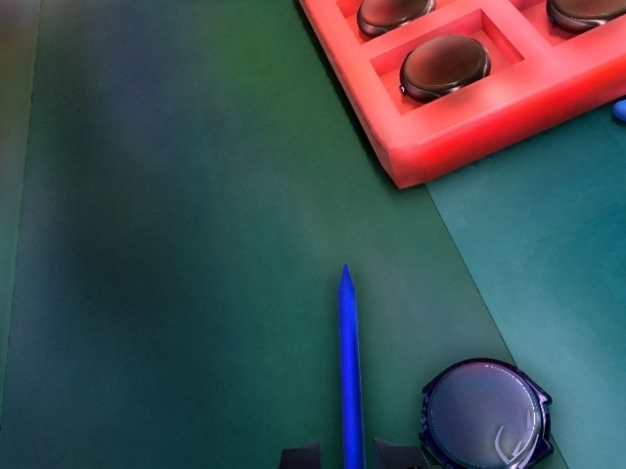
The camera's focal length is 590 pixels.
Determine the additional camera distance of pixel column 26, row 201 over pixel column 24, row 394. -> 9.4 cm
In this image, which is closer: pixel column 377, row 82 or pixel column 620, row 351? -> pixel column 620, row 351
Please compute the straight-line distance between pixel column 143, row 424 and pixel column 442, row 104. -> 21.4 cm
What's the straight distance from pixel column 26, row 201 over to pixel column 109, row 112? -> 8.8 cm
How far does pixel column 109, row 112 lie from the point of view of this shot? -> 43.9 cm
